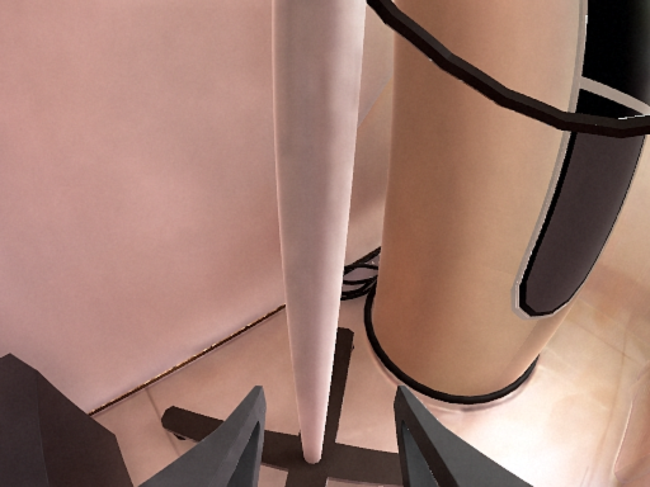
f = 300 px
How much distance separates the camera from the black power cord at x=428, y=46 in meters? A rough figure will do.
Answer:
0.06
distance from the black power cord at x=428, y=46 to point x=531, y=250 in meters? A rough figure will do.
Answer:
0.27
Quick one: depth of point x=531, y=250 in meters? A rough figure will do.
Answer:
0.25
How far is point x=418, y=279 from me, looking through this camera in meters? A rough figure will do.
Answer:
0.37
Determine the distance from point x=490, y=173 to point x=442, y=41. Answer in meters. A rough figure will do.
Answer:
0.13
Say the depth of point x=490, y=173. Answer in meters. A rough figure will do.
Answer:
0.24
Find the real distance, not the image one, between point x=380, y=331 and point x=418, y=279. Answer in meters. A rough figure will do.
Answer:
0.19
